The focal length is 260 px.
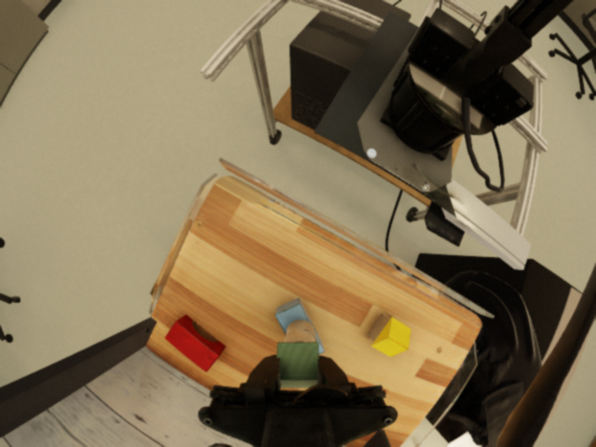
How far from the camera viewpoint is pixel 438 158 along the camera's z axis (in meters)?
0.259

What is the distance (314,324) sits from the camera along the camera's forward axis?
271mm

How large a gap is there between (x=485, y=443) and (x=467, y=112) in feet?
1.988

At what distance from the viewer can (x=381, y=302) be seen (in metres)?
0.274

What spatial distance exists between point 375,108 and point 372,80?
42mm

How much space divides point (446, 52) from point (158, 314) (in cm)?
39.4

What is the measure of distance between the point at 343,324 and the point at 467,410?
33.1 cm

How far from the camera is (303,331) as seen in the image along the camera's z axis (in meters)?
0.210

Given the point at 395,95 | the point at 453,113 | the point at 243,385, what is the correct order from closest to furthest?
1. the point at 243,385
2. the point at 453,113
3. the point at 395,95

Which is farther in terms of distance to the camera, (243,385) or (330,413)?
(243,385)

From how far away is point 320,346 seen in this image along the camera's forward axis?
0.241 meters

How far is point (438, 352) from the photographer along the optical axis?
0.882ft

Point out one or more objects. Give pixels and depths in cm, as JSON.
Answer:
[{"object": "blue block", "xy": [288, 308], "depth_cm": 24.5}, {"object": "yellow roof block", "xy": [399, 344], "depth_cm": 22.2}, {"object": "wooden cube", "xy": [373, 334], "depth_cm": 25.3}, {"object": "beige cylinder", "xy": [308, 325], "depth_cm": 23.0}, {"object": "red arch block", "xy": [206, 348], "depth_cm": 23.9}, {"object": "green roof block", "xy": [297, 354], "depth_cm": 16.1}]

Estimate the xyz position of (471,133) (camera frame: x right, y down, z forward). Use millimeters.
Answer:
(146, -75, 173)

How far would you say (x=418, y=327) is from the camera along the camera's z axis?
271 millimetres

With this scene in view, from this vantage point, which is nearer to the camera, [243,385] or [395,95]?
[243,385]

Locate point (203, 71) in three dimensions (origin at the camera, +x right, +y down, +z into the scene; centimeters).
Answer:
(-13.3, -21.5, 30.3)

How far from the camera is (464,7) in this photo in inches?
11.94
